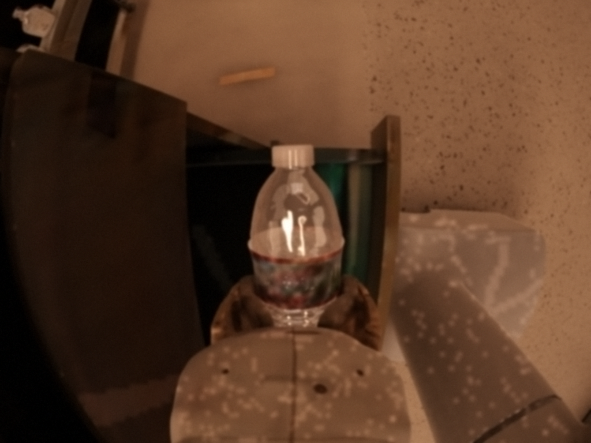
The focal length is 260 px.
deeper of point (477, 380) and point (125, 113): point (477, 380)
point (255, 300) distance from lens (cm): 15
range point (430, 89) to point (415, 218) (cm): 46
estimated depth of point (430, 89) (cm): 67
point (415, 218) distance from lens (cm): 56
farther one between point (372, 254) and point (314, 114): point (314, 114)
